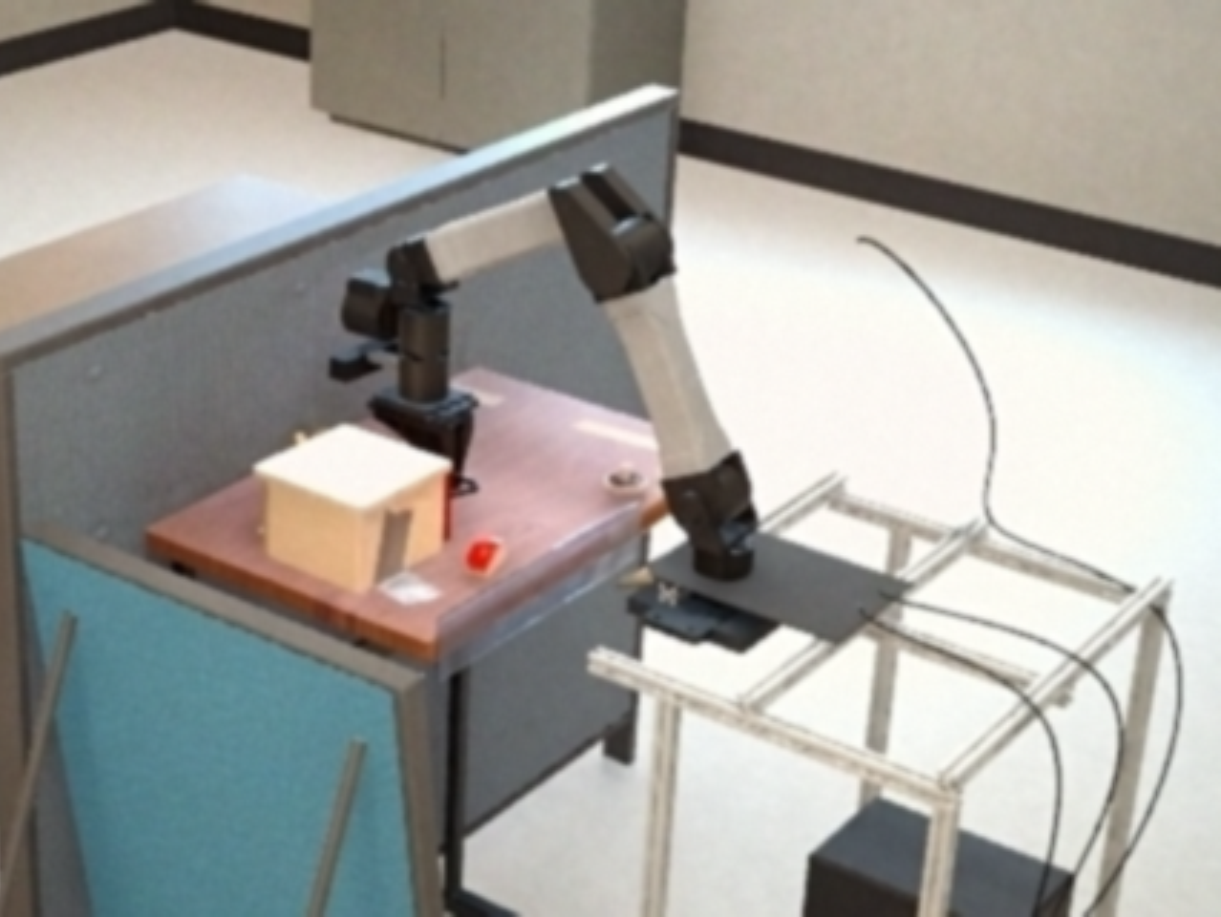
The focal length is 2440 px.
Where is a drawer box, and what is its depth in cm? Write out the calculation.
Pixel: (331, 543)
Edges: (263, 479), (441, 538)
Size in pixels = √((441 − 263)² + (538 − 479)²) = 188 px
Physical size ≈ 20.3 cm
Distance = focal length × physical size / size in pixels = 2440 × 20.3 / 188 = 263.5 cm
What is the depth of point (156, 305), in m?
2.544
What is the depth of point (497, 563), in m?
2.562
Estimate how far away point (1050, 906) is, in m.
2.625
